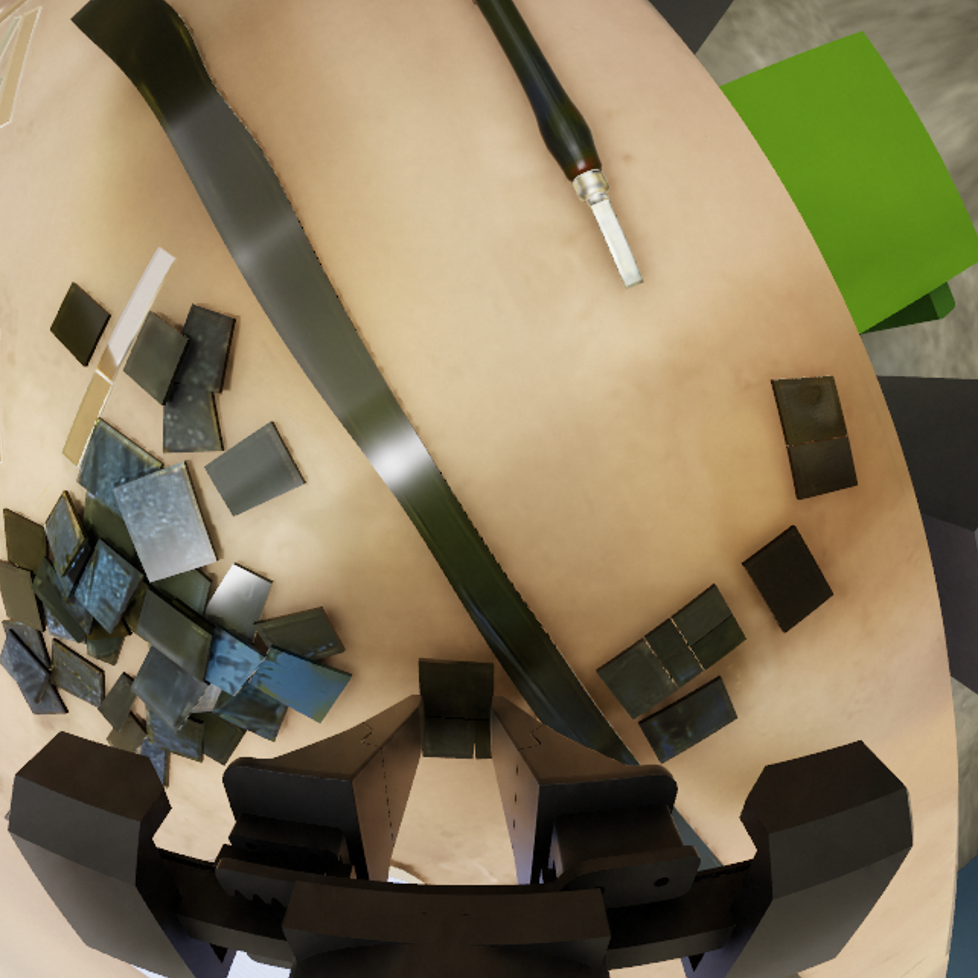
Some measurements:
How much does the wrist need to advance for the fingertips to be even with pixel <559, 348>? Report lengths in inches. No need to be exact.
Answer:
About 1 in.
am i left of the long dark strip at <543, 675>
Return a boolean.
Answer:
true
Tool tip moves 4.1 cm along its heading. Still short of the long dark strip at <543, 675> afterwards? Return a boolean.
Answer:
false
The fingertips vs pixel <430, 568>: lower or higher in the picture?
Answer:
In the picture, the fingertips appear lower than pixel <430, 568>.
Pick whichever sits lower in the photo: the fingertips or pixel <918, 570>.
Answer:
In the photo, the fingertips appear lower than pixel <918, 570>.
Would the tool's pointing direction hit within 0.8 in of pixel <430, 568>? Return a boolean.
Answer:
false
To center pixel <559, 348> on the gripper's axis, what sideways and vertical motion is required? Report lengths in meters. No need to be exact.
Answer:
It's 0.03 m right and 0.11 m up.
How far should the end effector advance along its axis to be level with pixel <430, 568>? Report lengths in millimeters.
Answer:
Still 23 mm.
